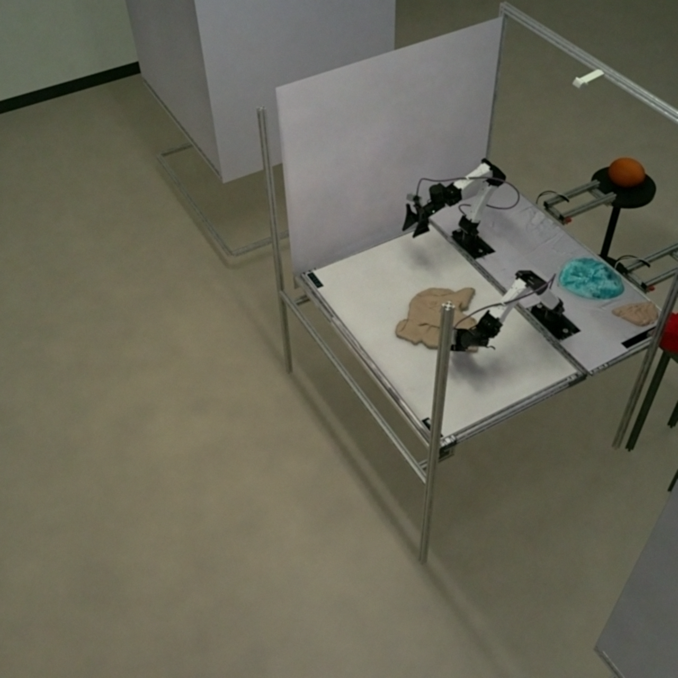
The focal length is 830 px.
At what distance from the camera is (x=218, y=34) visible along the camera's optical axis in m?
3.931

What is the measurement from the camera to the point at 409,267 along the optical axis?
12.832 ft

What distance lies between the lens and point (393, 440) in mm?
3402

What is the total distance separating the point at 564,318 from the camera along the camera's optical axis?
363.2 cm

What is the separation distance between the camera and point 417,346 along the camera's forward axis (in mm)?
3572

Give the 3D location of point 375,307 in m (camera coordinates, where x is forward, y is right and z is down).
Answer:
(3.738, 0.166, -0.142)

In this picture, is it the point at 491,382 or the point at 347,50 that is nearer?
the point at 491,382

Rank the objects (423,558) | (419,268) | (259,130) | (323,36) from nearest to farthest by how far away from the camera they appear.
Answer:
(259,130)
(423,558)
(419,268)
(323,36)

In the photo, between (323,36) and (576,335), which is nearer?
(576,335)

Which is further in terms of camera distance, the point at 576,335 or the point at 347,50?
the point at 347,50

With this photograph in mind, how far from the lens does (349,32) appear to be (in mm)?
4294

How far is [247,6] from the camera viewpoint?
391.2 centimetres

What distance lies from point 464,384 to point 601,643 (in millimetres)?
1145

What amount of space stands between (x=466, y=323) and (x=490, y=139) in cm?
102.9

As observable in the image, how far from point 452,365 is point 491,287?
1.710ft

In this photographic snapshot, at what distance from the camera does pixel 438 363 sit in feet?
8.933

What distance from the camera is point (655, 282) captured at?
12.355 feet

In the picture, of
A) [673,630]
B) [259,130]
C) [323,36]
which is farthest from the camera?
[323,36]

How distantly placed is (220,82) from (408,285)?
139.4cm

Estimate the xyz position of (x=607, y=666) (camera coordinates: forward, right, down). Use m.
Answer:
(2.689, 0.871, 1.062)

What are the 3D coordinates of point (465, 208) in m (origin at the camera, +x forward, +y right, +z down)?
(4.192, 0.642, -0.658)

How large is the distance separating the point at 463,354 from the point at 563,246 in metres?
0.873

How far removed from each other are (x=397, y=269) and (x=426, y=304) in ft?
1.014
